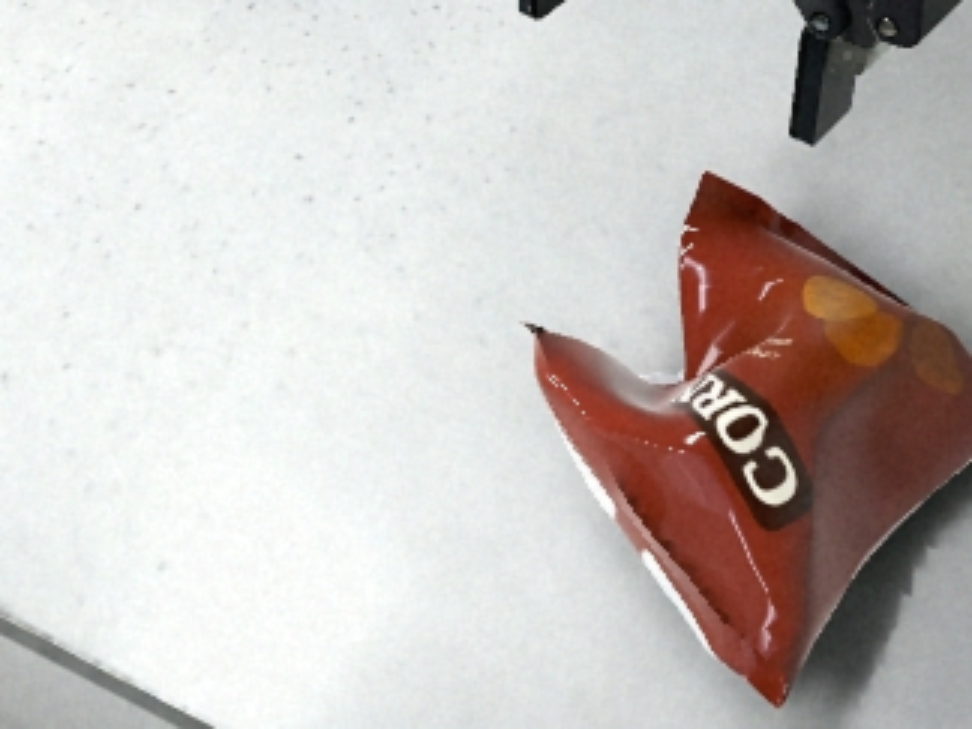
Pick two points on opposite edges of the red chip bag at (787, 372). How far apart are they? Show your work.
Physical size ≈ 10.9 cm
Opposite edges: (627, 537), (877, 282)
Apparent size = √((877 − 627)² + (537 − 282)²) = 357 px
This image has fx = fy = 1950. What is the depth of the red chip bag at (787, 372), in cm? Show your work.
Distance from the camera = focal length × physical size ÷ apparent size = 1950 × 10.9 ÷ 357 = 59.5 cm
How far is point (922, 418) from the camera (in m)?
0.577
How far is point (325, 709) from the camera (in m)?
0.581
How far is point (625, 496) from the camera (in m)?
0.565
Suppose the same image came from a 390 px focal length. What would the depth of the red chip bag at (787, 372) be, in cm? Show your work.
Distance from the camera = focal length × physical size ÷ apparent size = 390 × 10.9 ÷ 357 = 11.9 cm
